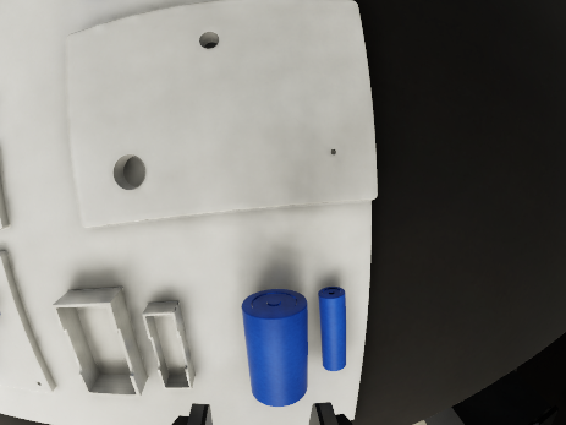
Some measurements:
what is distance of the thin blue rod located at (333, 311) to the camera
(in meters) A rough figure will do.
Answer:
0.16 m
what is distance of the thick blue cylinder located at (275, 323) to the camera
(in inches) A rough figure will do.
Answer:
5 in
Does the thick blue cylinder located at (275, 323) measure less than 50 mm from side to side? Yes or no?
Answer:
yes
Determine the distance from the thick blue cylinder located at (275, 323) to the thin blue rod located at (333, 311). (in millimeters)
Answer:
38 mm
